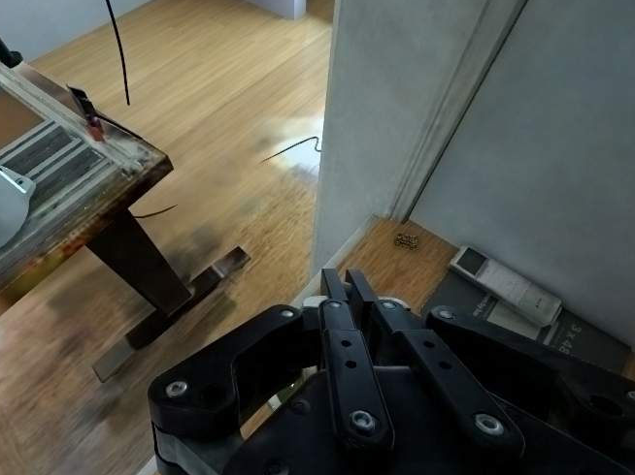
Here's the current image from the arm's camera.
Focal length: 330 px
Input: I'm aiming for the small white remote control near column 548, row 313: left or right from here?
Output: right
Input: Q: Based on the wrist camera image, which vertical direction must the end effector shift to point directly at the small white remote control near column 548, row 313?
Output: down
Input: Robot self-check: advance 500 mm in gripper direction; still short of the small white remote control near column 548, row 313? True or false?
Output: false
